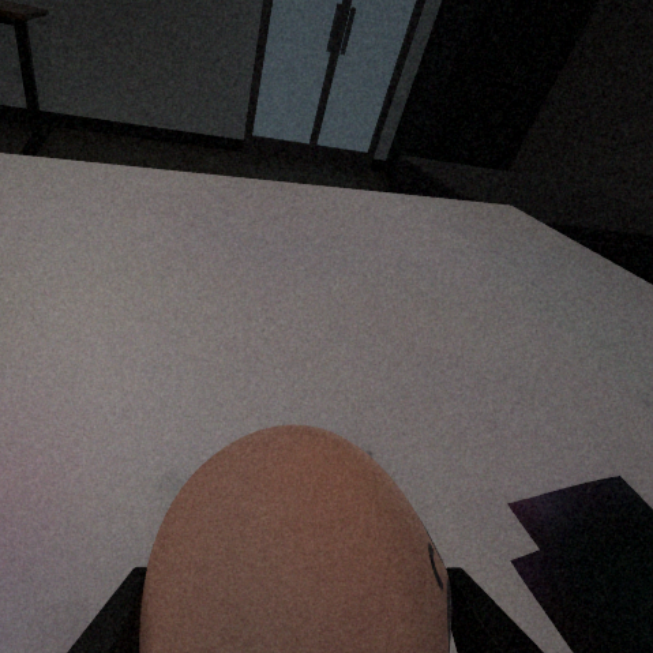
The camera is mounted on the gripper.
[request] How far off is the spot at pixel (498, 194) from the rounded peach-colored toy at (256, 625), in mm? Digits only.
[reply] 1308
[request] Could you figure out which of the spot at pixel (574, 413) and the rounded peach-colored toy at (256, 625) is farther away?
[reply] spot at pixel (574, 413)
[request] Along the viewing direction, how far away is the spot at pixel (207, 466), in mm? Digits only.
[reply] 109
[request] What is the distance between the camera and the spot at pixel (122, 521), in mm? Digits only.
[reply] 174
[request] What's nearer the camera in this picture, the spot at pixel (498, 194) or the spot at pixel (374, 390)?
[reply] spot at pixel (374, 390)
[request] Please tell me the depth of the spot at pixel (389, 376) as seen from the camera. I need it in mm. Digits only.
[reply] 320
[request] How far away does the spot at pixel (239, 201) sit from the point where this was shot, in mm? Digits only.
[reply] 530
